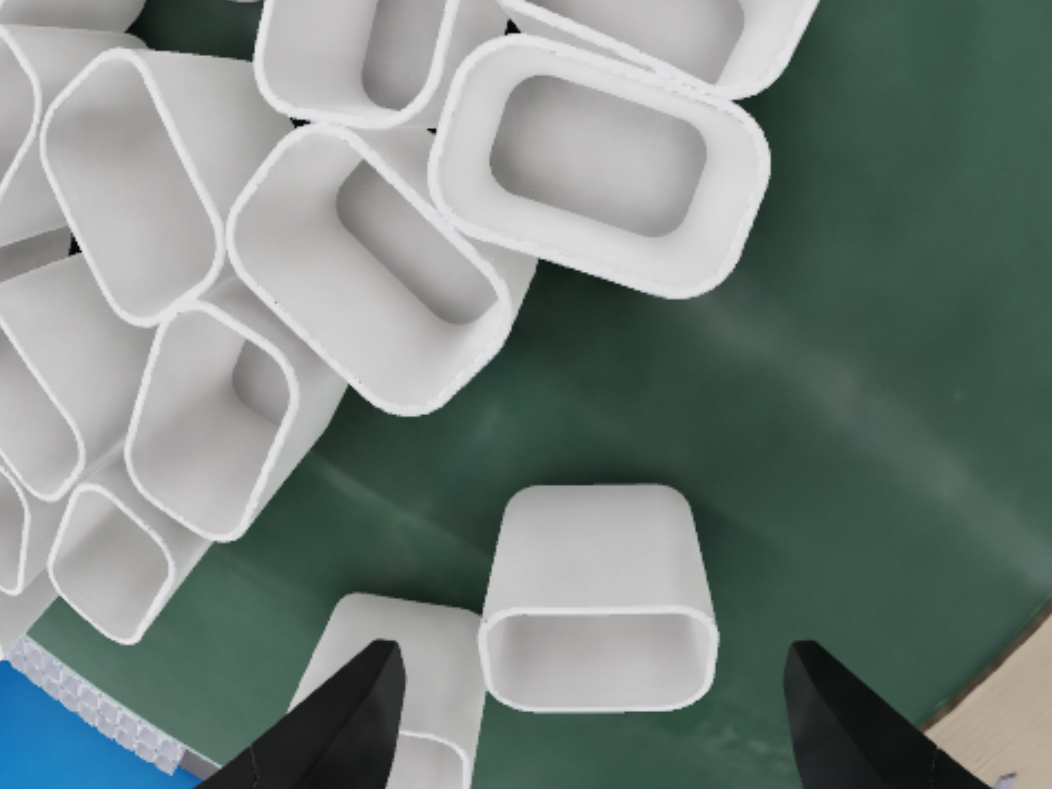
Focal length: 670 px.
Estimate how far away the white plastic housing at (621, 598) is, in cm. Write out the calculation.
Real size ≈ 4.0 cm
Edges: (485, 598), (710, 598)
Size in the image = 710 - 485 = 225 px
Depth = focal length × real size / size in the image = 670 × 4.0 / 225 = 11.9 cm
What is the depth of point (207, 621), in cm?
16.6
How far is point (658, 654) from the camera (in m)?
0.130
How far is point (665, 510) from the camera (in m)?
0.136
